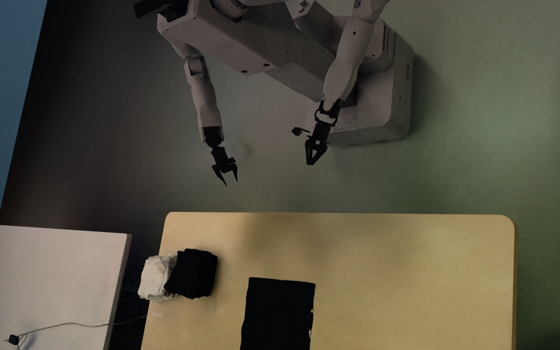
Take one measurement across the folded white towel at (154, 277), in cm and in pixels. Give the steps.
Physical size: about 16.1 cm
Endpoints: (149, 296), (160, 259)
Size in pixels = sqrt((160 - 149)^2 + (296 - 259)^2) = 39 px
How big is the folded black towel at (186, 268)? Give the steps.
Physical size: about 16.5 cm
Endpoints: (179, 294), (191, 253)
Size in pixels = sqrt((191 - 179)^2 + (294 - 253)^2) = 43 px
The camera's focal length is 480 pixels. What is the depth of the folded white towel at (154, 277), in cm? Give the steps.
Distance = focal length * physical size / size in pixels = 480 * 16.1 / 39 = 198.2 cm
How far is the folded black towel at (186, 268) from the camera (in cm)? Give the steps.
Distance = focal length * physical size / size in pixels = 480 * 16.5 / 43 = 184.2 cm
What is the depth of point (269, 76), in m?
3.172
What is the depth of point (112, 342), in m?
2.730
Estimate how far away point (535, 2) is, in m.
2.142
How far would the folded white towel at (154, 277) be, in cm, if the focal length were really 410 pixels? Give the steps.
Distance = focal length * physical size / size in pixels = 410 * 16.1 / 39 = 169.3 cm
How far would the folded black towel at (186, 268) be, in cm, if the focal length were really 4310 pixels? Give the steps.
Distance = focal length * physical size / size in pixels = 4310 * 16.5 / 43 = 1653.8 cm
